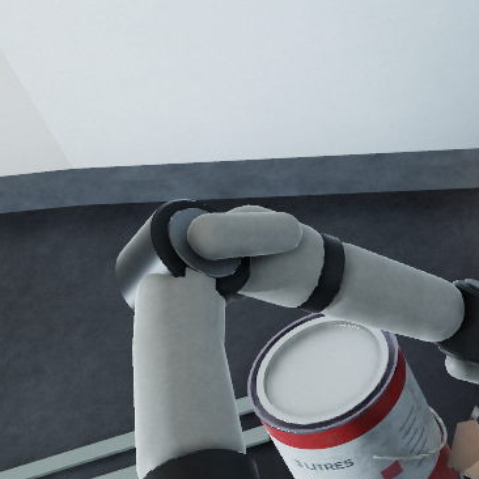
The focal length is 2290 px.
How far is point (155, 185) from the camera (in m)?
2.621
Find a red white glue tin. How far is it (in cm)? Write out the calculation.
Location: (357, 465)
Opposite edges: (294, 476), (425, 399)
Apparent size = √((425 - 294)² + (476 - 399)²) = 152 px
Real size ≈ 14.0 cm
Distance = focal length × real size / apparent size = 2290 × 14.0 / 152 = 210.9 cm
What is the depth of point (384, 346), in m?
2.081
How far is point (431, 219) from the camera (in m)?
2.493
